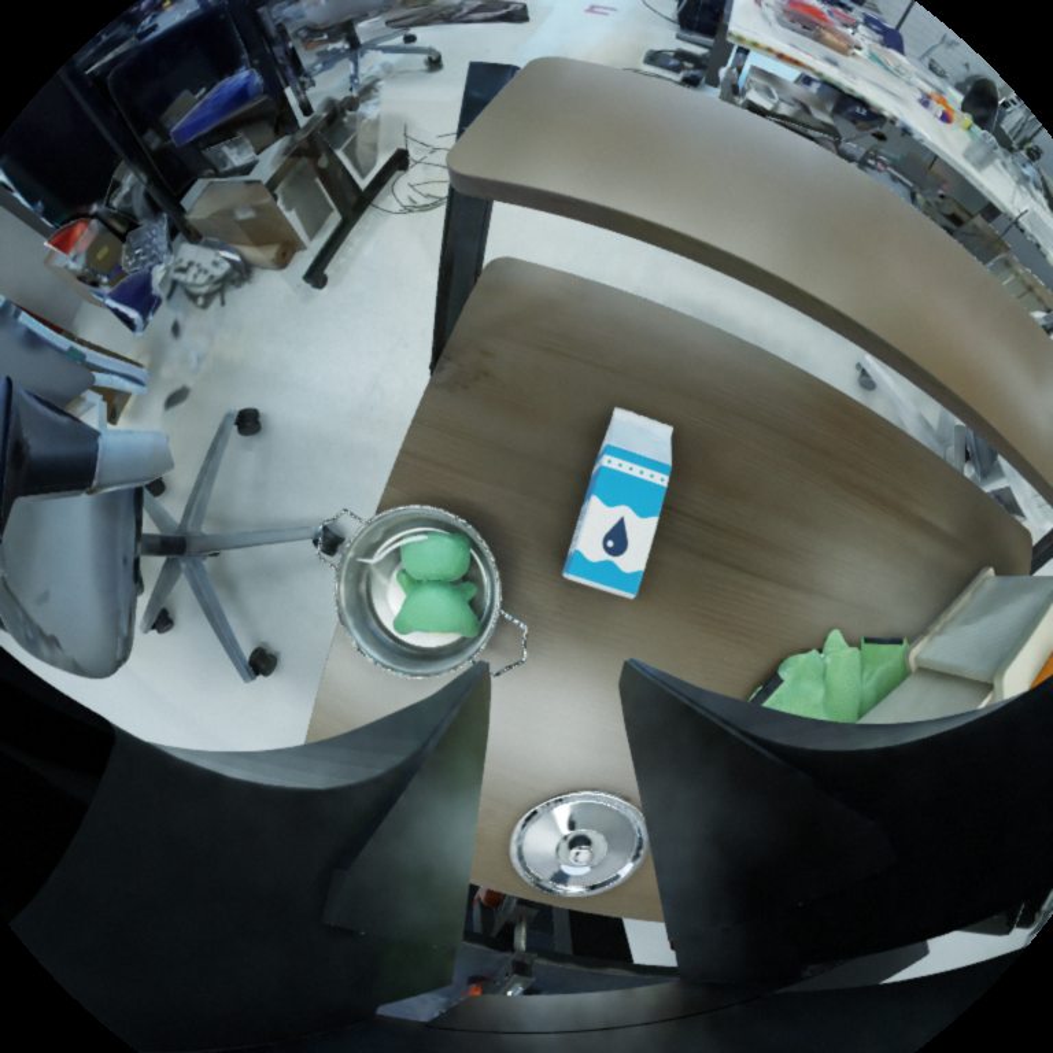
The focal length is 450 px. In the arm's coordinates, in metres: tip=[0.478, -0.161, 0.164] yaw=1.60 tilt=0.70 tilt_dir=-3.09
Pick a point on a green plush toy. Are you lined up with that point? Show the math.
Green plush toy: at (446, 560)
Going straight down, the gripper lands at: (543, 608)
Offset right in the image ≈ -0.054 m
Offset up in the image ≈ 0.030 m
Image right, in the arm's axes = (cos(yaw), sin(yaw)) = (cos(1.60), sin(1.60)) = (-0.029, 1.000)
Image up, in the arm's axes = (-sin(yaw), cos(yaw)) = (-1.000, -0.029)
Move = offset right × image right + offset up × image up = -0.054 × (-0.029, 1.000) + 0.030 × (-1.000, -0.029) = (-0.028, -0.055) m
Goal = tip + move = (0.478, -0.161) + (-0.028, -0.055) = (0.450, -0.216) m
Distance to move = √((-0.028)² + (-0.055)²) = 0.062 m
Lined up (within 0.02 m)? 0.062 ≥ 0.02, so no
